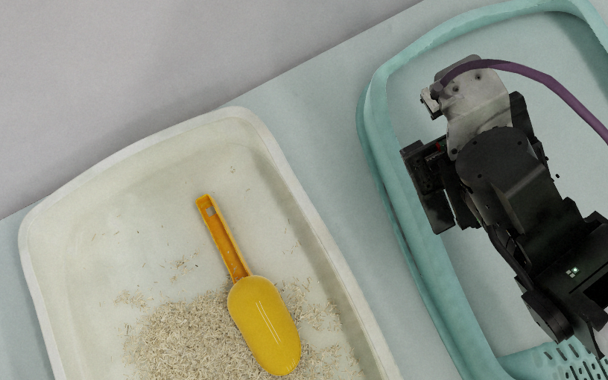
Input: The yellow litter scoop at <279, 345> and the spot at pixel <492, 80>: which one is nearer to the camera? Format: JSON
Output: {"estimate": "spot at pixel <492, 80>"}
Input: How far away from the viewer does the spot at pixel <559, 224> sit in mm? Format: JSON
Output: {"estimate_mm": 620}
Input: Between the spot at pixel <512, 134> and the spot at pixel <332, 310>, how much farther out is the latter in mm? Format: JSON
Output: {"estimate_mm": 339}
